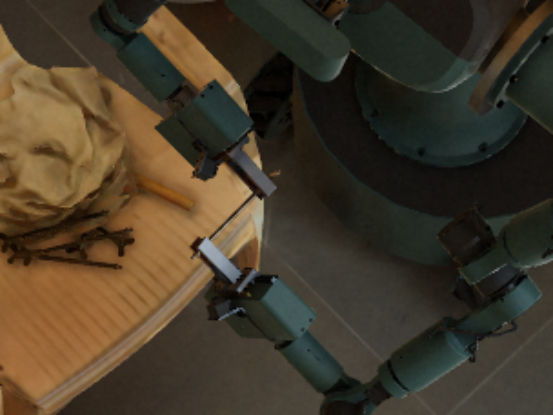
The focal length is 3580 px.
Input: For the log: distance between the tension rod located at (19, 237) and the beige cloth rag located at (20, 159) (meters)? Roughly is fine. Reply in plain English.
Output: The actual distance between the tension rod located at (19, 237) and the beige cloth rag located at (20, 159) is close to 0.1 m.
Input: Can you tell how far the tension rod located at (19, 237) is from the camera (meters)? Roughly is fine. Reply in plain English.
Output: The z-distance from the camera to the tension rod located at (19, 237) is 4.8 m.
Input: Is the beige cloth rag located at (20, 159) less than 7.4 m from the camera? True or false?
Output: True
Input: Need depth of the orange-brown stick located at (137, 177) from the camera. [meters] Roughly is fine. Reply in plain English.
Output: From the viewpoint of this photo, the orange-brown stick located at (137, 177) is 4.8 m away.
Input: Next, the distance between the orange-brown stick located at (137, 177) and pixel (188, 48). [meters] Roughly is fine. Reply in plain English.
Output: The orange-brown stick located at (137, 177) and pixel (188, 48) are 0.2 m apart.
